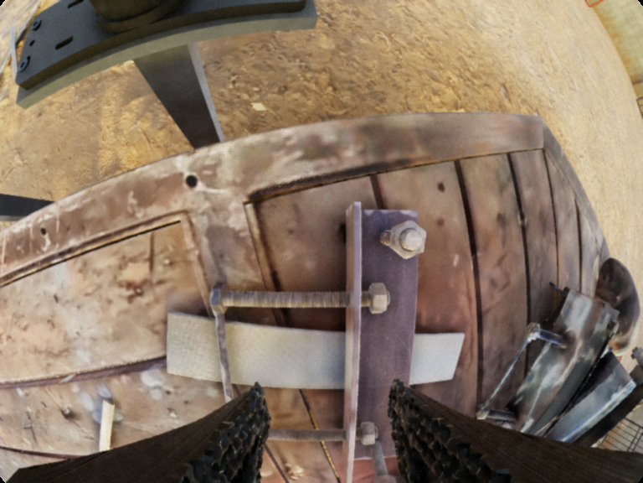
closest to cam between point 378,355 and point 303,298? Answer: Point 303,298
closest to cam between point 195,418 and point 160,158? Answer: Point 195,418
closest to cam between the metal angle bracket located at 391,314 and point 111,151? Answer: The metal angle bracket located at 391,314
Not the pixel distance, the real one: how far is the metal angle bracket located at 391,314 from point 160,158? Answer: 85.3 cm
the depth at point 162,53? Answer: 13.9 cm
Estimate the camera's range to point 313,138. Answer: 14.1 cm
